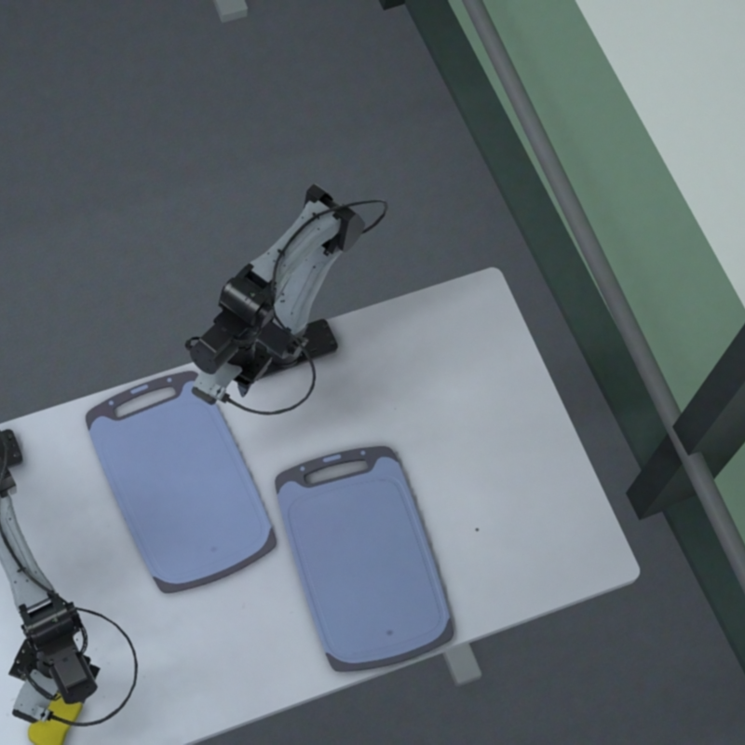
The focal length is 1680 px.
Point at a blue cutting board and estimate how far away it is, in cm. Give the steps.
Position in the image: (332, 532)
Edge pixels: (328, 454), (397, 662)
Size in the image = sqrt((397 - 328)**2 + (662 - 454)**2) = 219 px
True size ~ 40.1 cm
Depth = focal length * true size / size in the image = 1680 * 40.1 / 219 = 307.6 cm
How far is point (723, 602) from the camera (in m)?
3.802
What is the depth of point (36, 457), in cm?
306.2
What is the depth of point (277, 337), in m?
3.023
